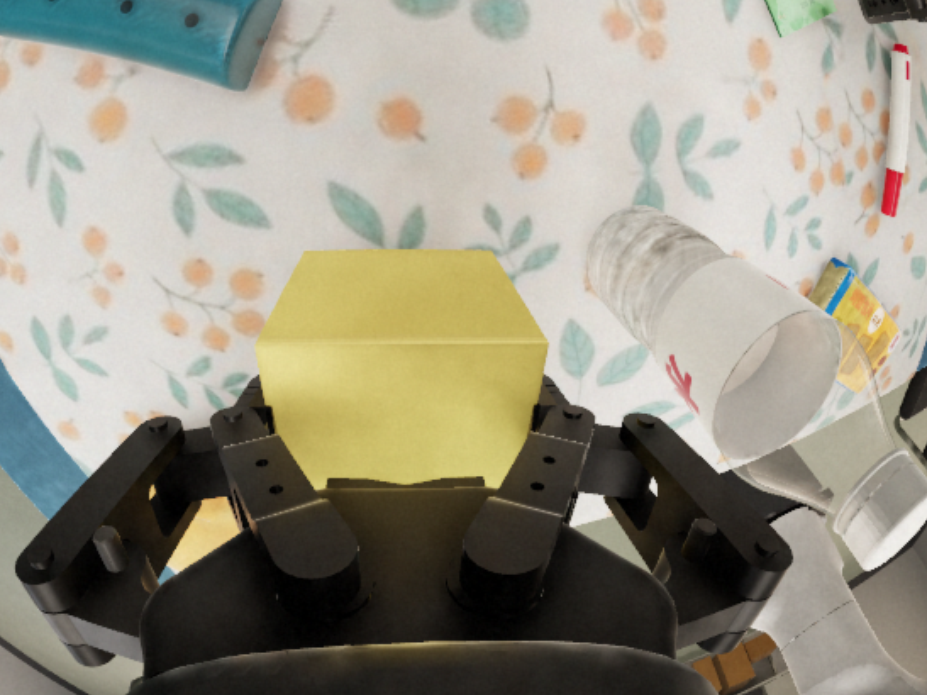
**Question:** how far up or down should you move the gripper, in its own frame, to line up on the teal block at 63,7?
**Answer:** 6.8 inches up

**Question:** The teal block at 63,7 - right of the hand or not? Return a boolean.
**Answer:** false

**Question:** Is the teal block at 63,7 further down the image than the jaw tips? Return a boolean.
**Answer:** false

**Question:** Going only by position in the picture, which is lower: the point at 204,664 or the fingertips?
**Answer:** the point at 204,664

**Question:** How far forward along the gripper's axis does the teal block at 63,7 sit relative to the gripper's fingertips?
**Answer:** 2.0 inches

